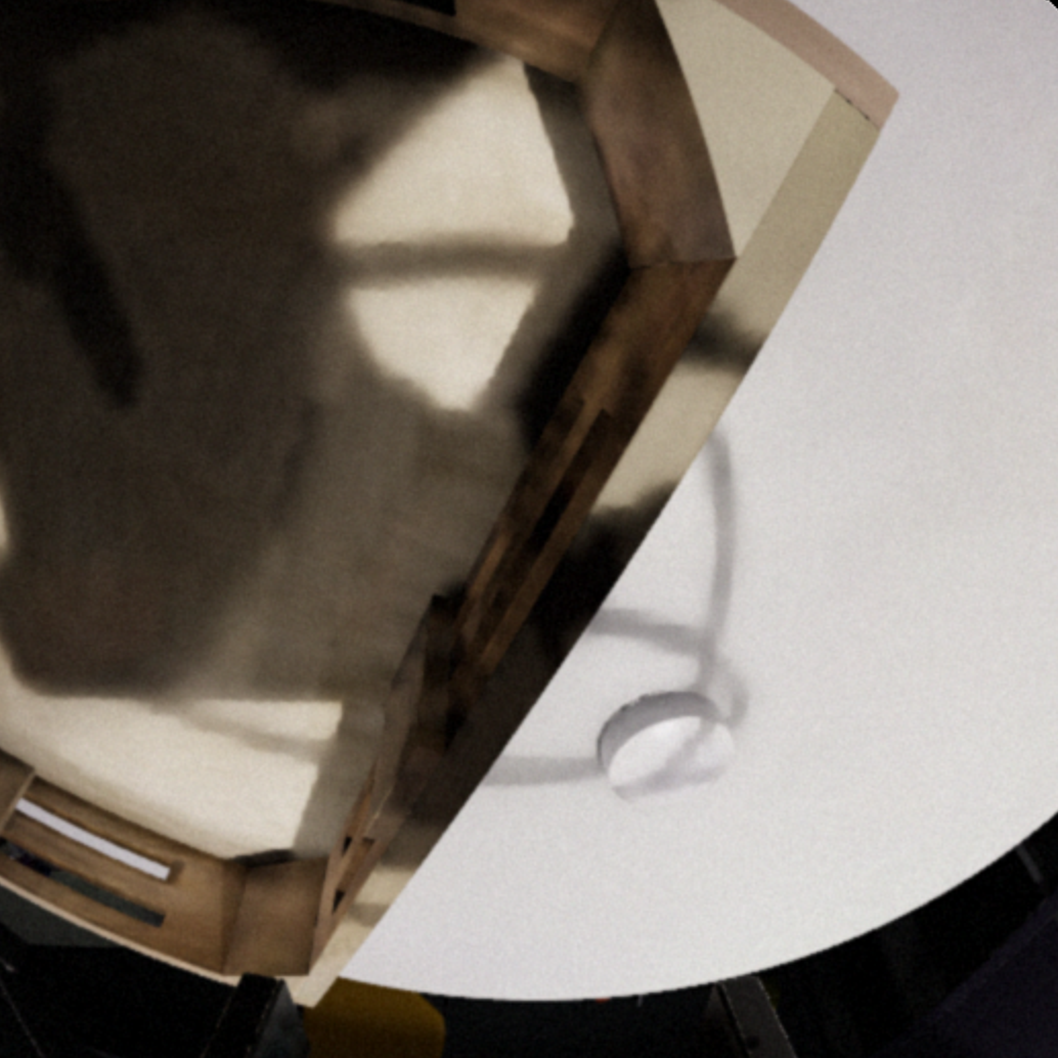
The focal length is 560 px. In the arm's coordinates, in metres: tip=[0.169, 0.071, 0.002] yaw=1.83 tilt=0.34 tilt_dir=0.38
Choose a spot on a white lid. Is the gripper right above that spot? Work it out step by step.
White lid: at (670, 758)
Where the gripper would land: (489, 684)
Offset right in the picture ≈ 0.051 m
Offset up in the picture ≈ -0.022 m
Picture right, in the arm's axes = (cos(yaw), sin(yaw)) = (cos(1.83), sin(1.83)) = (-0.256, 0.967)
Picture up, in the arm's axes = (-sin(yaw), cos(yaw)) = (-0.967, -0.256)
Move = offset right · picture right + offset up · picture up = 0.051 · (-0.256, 0.967) + (-0.022) · (-0.967, -0.256) = (0.008, 0.055) m
Goal = tip + move = (0.169, 0.071) + (0.008, 0.055) = (0.177, 0.126) m
Distance to move = √(0.008² + 0.055²) = 0.056 m
Lined up (within 0.02 m)? 0.056 ≥ 0.02, so no
